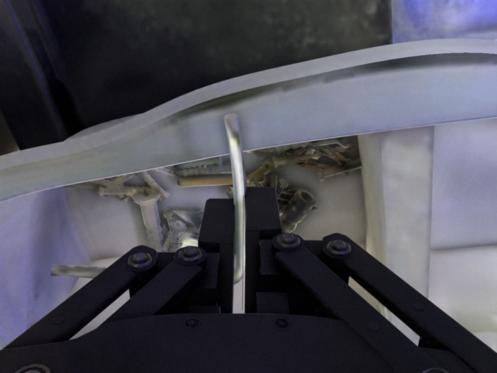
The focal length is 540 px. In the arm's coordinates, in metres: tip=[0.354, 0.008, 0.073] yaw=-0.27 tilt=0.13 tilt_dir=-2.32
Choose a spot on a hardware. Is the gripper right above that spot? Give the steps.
Hardware: at (98, 184)
Going straight down, the gripper lands at: (252, 107)
Error right in the image ≈ -0.063 m
Error up in the image ≈ -0.039 m
Image right, in the arm's axes = (cos(yaw), sin(yaw)) = (cos(-0.27), sin(-0.27)) = (0.964, -0.267)
Image up, in the arm's axes = (-sin(yaw), cos(yaw)) = (0.267, 0.964)
Move = error right × image right + error up × image up = -0.063 × (0.964, -0.267) + (-0.039) × (0.267, 0.964) = (-0.071, -0.021) m
New position = tip + move = (0.354, 0.008) + (-0.071, -0.021) = (0.283, -0.013) m
Distance to move = √((-0.071)² + (-0.021)²) = 0.074 m
Lined up (within 0.02 m)? 0.074 ≥ 0.02, so no
